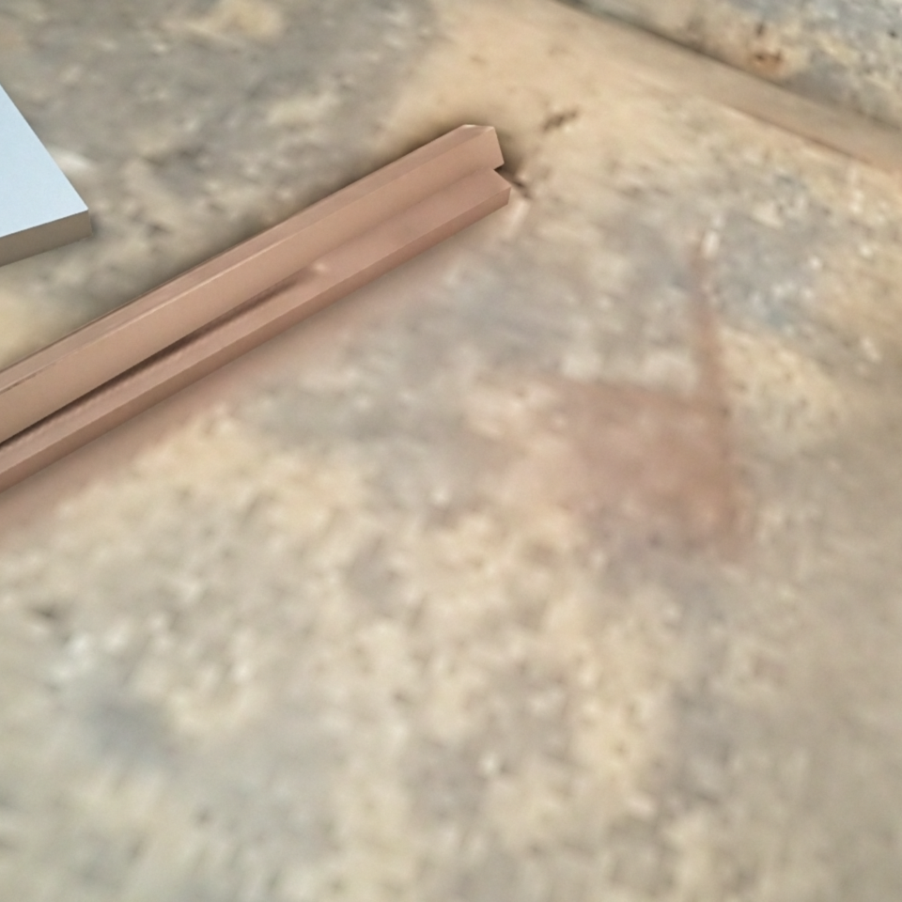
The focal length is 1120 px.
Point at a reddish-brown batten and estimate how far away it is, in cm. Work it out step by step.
Position in the image: (185, 366)
Edge pixels: (226, 311), (248, 351)
Size in pixels = √((248 − 226)² + (351 − 311)²) = 46 px
Physical size ≈ 1.4 cm
Distance from the camera = focal length × physical size ÷ size in pixels = 1120 × 1.4 ÷ 46 = 34.1 cm
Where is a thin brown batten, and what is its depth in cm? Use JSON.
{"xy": [25, 380], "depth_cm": 31.5}
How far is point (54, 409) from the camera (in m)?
0.322
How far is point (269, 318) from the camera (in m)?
0.356
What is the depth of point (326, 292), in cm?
36.8
